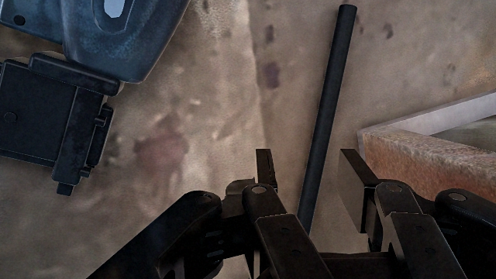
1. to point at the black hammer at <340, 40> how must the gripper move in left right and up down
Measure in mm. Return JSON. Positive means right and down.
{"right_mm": 48, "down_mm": -44}
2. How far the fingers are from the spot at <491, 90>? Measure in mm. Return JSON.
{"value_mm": 278}
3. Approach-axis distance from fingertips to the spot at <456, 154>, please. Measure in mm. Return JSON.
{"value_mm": 49}
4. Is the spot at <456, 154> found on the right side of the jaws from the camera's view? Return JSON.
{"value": true}
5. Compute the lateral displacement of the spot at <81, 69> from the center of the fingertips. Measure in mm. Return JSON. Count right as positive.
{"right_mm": -124}
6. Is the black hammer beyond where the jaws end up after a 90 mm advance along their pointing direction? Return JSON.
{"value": true}
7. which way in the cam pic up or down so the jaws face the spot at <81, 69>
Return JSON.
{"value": "up"}
